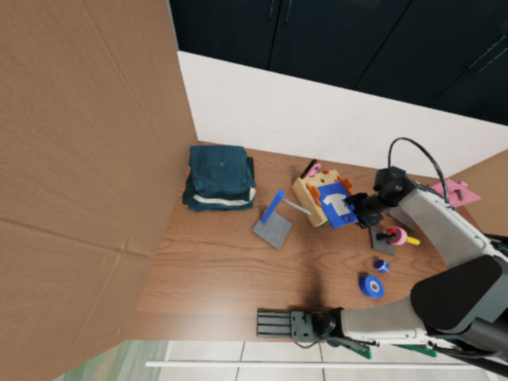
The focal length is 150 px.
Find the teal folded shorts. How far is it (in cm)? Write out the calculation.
Pixel: (229, 175)
Opposite edges: (192, 172), (248, 166)
Size in pixels = √((248 - 192)² + (172 - 166)²) = 56 px
True size ≈ 24.5 cm
Distance from the camera = focal length · true size / size in pixels = 150 · 24.5 / 56 = 65.6 cm
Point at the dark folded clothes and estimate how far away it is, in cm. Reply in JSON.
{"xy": [239, 204], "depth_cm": 62.4}
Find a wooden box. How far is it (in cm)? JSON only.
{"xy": [305, 195], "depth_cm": 68.7}
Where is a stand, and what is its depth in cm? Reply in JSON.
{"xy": [275, 230], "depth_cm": 63.0}
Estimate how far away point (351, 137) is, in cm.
77.4
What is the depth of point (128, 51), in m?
0.33
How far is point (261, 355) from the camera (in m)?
0.97
